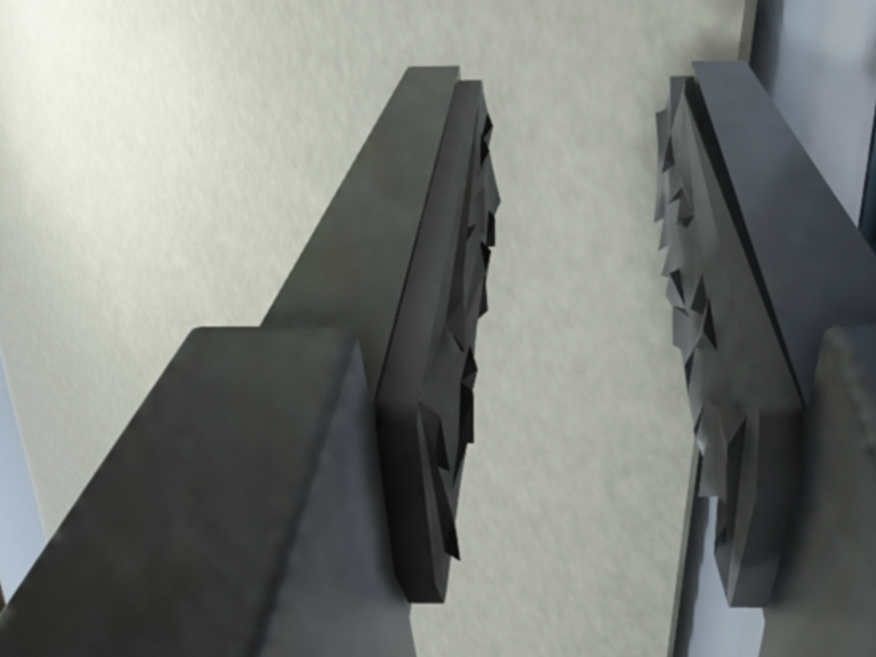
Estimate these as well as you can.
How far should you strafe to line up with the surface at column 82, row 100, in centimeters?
About 12.0 centimeters to the left.

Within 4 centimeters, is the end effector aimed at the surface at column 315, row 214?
No

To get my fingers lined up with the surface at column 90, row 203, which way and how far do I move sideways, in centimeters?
Roughly 12.7 centimeters to the left for the surface at column 90, row 203.

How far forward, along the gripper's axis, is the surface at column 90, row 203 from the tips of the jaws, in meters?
Estimated 0.127 meters.

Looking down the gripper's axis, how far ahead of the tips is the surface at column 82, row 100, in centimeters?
Still 12.6 centimeters.

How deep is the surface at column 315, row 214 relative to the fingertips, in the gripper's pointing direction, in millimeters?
60 millimeters along the approach axis.

